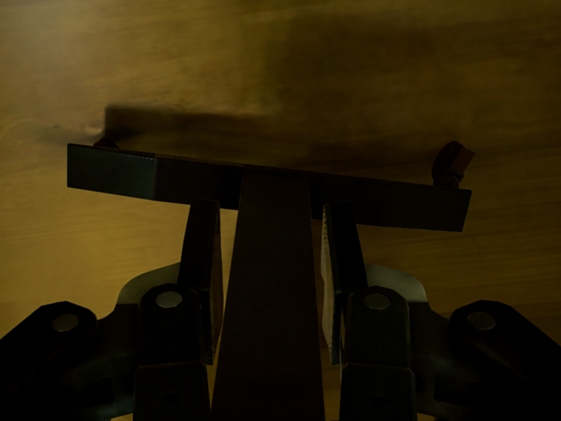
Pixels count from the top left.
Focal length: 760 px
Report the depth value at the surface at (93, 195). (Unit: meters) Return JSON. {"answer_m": 1.316}
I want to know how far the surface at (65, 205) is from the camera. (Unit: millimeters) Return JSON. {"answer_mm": 1324}
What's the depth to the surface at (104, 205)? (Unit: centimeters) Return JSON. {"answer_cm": 132.4}
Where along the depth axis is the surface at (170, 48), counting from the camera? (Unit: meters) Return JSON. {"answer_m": 1.211}
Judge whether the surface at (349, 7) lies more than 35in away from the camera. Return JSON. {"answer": true}
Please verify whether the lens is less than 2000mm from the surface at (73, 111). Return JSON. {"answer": true}
